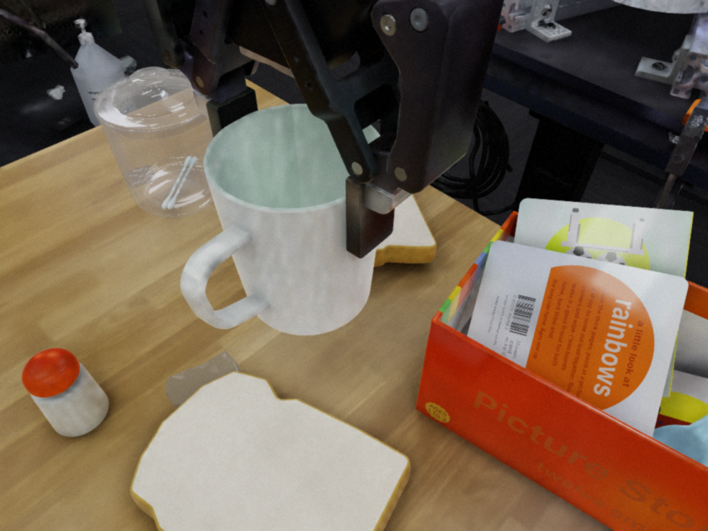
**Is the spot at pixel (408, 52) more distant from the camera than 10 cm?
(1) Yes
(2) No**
(1)

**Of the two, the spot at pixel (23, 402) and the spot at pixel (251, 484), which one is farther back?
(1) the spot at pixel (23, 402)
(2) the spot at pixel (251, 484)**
(1)

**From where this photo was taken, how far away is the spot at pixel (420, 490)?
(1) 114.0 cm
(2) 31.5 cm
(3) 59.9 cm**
(2)

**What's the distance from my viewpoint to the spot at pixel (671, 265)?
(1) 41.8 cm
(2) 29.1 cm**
(2)

